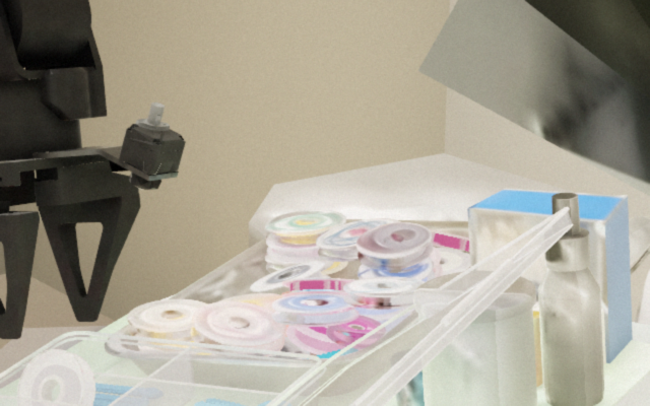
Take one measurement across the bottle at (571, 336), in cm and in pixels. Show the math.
True size ≈ 3.5 cm
Edge pixels: (540, 338), (602, 335)
Size in pixels = √((602 − 540)² + (338 − 335)²) = 62 px
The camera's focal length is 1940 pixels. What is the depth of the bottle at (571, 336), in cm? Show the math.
Depth = focal length × true size ÷ size in pixels = 1940 × 3.5 ÷ 62 = 109.5 cm
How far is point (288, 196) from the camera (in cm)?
204.8
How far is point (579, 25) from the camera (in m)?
1.65
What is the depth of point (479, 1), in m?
1.78
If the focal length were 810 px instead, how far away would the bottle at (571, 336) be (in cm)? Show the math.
Depth = focal length × true size ÷ size in pixels = 810 × 3.5 ÷ 62 = 45.7 cm
